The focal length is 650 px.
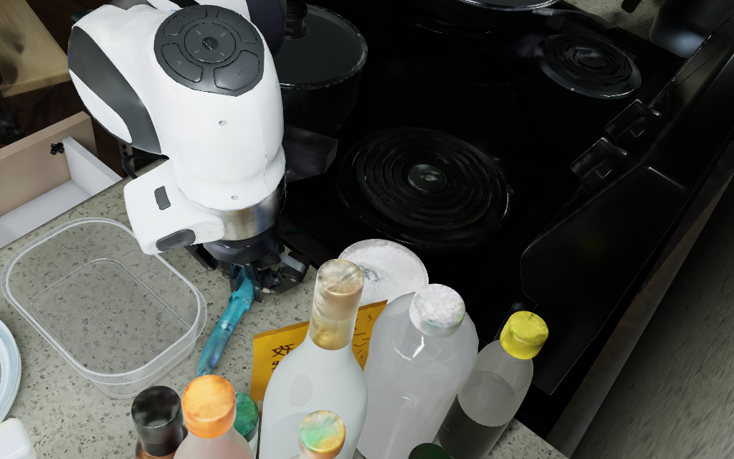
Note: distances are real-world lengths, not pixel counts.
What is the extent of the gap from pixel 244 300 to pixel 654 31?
96.0 centimetres

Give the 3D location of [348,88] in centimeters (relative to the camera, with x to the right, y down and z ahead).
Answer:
(-2.3, -17.2, 78.6)

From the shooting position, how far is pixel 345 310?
39.2cm

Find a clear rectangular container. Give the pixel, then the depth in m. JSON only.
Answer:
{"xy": [137, 350], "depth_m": 0.647}

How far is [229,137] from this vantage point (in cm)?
43.1

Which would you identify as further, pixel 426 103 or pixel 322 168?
pixel 426 103

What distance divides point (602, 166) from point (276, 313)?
374 mm

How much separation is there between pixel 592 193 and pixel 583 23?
76.7 centimetres

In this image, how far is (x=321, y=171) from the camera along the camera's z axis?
0.598 metres

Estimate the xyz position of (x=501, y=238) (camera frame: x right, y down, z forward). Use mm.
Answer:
(160, 11, 770)

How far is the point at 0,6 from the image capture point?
1.098 meters

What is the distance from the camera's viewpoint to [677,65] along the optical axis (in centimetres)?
108.7

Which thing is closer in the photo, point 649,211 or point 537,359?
point 649,211

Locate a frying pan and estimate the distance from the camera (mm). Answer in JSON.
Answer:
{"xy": [458, 16], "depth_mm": 1025}

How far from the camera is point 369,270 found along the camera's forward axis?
586 millimetres

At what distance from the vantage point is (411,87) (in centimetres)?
94.8

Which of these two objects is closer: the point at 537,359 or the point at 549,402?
the point at 537,359

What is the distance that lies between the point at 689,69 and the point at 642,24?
26.89 inches

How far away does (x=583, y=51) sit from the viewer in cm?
106.5
